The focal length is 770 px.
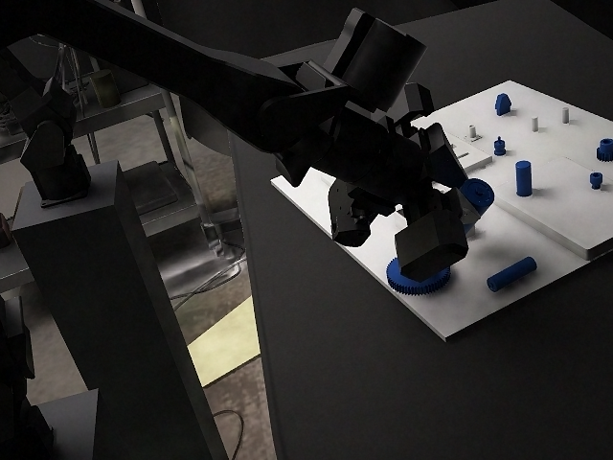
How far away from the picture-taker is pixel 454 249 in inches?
24.87

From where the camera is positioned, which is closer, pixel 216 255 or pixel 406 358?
pixel 406 358

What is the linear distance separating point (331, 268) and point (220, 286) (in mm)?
1563

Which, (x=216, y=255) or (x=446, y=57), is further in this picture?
(x=216, y=255)

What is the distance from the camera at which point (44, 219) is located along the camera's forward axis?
1.039 metres

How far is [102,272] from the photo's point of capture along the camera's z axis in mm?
1088

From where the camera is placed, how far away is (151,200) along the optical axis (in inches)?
93.31

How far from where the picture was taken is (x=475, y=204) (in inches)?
28.52

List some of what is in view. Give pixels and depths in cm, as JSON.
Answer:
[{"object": "blue cylinder peg", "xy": [525, 180], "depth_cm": 81.3}, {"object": "dark tin", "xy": [108, 89], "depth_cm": 213.4}, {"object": "thin blue cylinder", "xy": [507, 273], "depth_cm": 72.2}, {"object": "cart", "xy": [182, 209], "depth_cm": 234.6}]

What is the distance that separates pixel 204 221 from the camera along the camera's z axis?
7.830 feet

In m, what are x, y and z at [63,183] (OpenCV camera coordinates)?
(-0.331, -0.063, 1.055)

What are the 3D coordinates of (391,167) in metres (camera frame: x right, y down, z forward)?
(0.070, -0.052, 0.641)

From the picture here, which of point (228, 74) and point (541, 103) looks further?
point (541, 103)

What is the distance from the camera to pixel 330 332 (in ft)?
2.405

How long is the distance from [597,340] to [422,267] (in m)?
0.163

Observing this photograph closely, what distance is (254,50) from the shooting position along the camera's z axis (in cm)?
224.2

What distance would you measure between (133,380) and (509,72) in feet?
2.415

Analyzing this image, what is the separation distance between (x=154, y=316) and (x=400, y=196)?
583 mm
